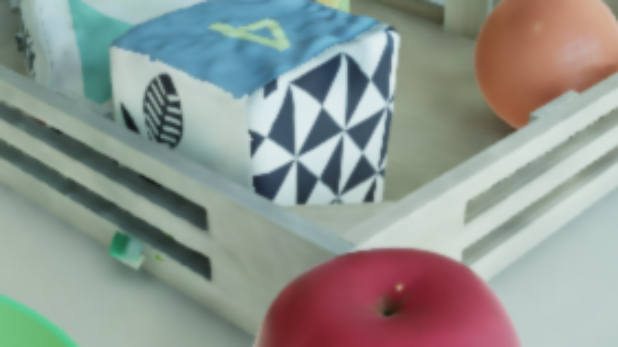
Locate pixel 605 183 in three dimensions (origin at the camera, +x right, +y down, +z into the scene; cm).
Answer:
(13.1, 0.4, 45.3)

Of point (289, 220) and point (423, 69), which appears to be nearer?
point (289, 220)

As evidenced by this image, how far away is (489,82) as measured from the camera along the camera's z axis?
0.47 metres

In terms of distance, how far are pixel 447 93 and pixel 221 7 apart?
0.545ft

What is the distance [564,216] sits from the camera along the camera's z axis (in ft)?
1.42

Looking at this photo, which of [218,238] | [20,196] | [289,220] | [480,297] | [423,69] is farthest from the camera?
[423,69]

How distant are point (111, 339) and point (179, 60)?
10.2cm

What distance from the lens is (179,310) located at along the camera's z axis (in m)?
0.39

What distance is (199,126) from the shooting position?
37.3 cm

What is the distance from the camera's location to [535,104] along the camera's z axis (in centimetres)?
46.4

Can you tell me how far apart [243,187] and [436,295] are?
11.1cm

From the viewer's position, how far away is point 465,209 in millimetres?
382

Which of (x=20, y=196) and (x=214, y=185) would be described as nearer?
(x=214, y=185)

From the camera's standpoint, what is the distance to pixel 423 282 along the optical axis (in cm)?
27.2

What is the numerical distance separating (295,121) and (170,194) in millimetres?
61

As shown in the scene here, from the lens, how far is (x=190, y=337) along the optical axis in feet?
1.23

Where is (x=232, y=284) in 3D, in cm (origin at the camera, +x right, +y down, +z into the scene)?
(-2.7, 3.9, 37.1)

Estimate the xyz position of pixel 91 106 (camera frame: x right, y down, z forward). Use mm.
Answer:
(-85, -26, 414)

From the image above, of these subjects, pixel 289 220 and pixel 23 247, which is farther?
pixel 23 247

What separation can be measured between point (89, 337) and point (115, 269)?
42mm

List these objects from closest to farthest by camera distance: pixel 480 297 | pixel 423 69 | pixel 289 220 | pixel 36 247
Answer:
1. pixel 480 297
2. pixel 289 220
3. pixel 36 247
4. pixel 423 69

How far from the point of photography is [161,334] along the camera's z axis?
376mm

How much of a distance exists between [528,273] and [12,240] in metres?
0.21
